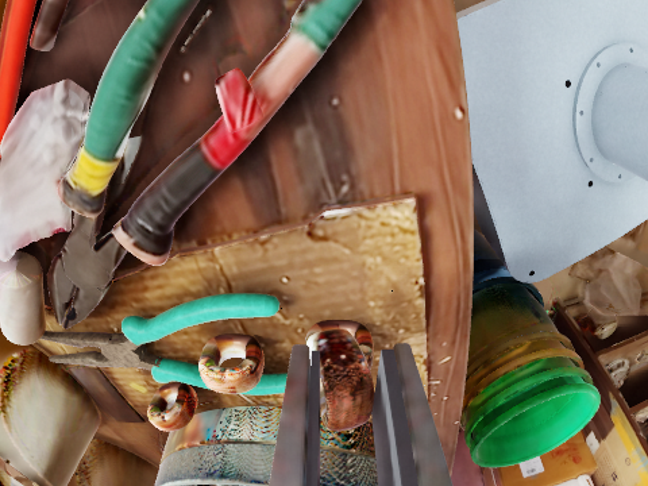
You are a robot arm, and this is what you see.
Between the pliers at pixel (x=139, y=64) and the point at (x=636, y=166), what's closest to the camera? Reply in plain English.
From the camera's viewpoint, the closer of the pliers at pixel (x=139, y=64) and the point at (x=636, y=166) is the pliers at pixel (x=139, y=64).
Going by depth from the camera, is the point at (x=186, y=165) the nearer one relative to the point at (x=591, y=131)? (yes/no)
Yes.
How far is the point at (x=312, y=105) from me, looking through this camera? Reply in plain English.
From the lens, the point at (x=312, y=105) is about 111 millimeters away.
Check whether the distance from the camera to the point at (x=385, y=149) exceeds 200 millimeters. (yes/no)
No.
